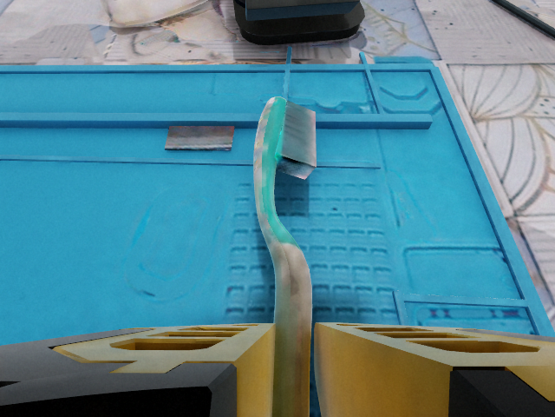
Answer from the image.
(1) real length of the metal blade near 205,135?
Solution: About 3.3 centimetres.
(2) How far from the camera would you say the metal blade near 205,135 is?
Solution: About 15.5 centimetres.
